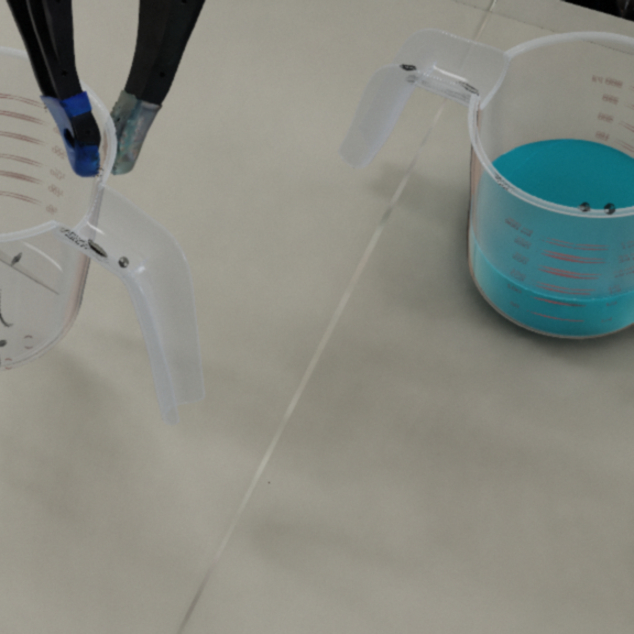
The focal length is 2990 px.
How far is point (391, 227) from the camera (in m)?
1.157
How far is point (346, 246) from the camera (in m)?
1.151
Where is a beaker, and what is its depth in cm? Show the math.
Position in the image: (521, 177)
Edges: (485, 44), (485, 300)
Size in the image = 300 - 44 = 256 px
Actual size: about 9.7 cm
Depth = focal length * actual size / size in the image = 2990 * 9.7 / 256 = 113.3 cm
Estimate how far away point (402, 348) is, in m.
1.119
